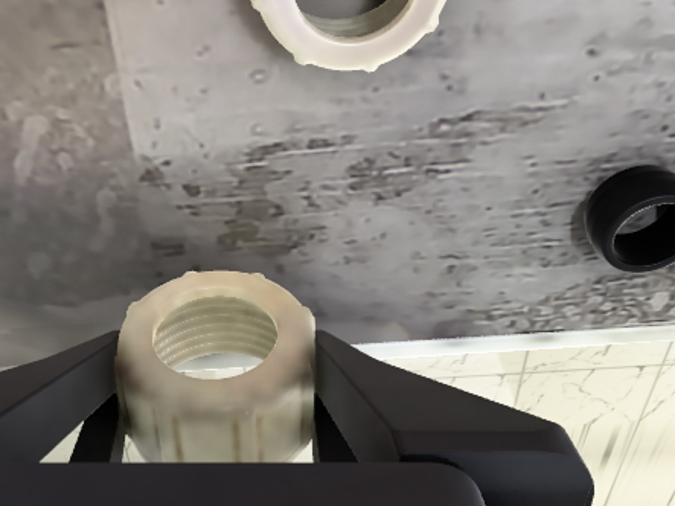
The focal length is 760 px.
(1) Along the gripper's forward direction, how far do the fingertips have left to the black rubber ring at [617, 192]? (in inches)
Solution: 1.9
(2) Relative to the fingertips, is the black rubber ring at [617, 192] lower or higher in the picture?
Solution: higher
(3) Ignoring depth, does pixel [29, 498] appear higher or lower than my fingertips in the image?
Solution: lower
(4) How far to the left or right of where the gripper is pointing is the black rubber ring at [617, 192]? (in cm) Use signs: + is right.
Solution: 9.8
